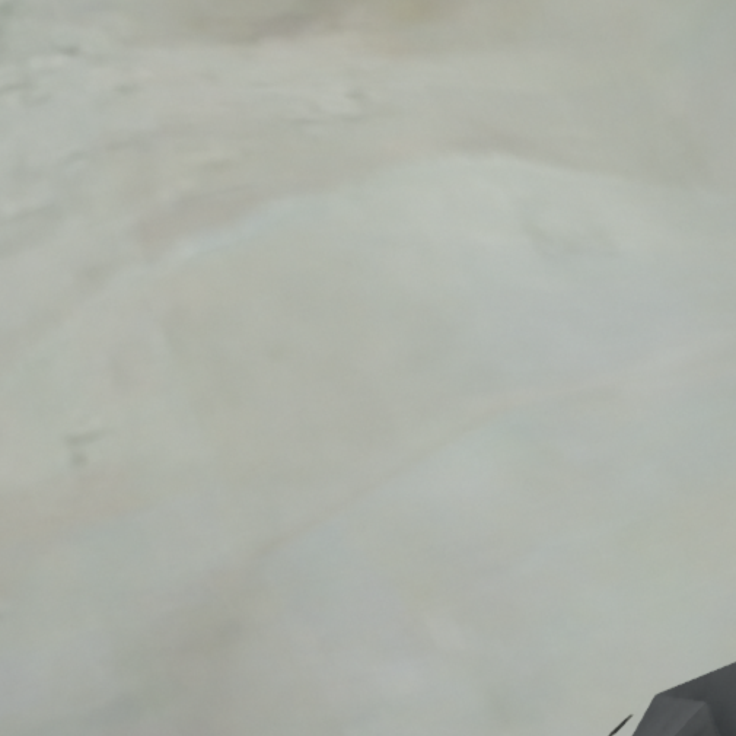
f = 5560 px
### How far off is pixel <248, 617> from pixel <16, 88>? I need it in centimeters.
Around 13.3 centimetres.

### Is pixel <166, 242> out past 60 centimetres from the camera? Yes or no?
Yes

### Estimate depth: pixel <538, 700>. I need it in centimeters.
About 91.2 centimetres.

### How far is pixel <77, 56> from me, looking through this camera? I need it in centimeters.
It's about 101.2 centimetres away.

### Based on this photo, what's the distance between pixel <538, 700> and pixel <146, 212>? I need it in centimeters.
~12.9 centimetres

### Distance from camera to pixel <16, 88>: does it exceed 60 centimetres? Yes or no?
Yes

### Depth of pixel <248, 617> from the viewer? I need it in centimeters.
Somewhere near 92.0 centimetres.

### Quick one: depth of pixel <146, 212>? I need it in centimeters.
98.5 centimetres or so.

